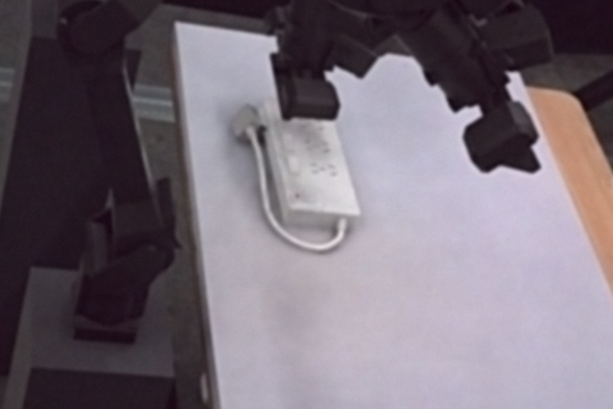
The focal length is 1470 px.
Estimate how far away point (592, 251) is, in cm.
179.2
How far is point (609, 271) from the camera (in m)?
1.81
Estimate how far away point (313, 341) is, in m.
1.54
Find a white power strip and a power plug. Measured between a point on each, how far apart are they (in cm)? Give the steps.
White power strip: pixel (320, 179), depth ≈ 171.5 cm
Power plug: pixel (249, 122), depth ≈ 175.4 cm
Offset across the image ≈ 10.9 cm
Depth offset = 175.4 − 171.5 = 3.9 cm
Distance = √(offset across the image² + depth offset²) = √(10.9² + 3.9²) = 11.6 cm
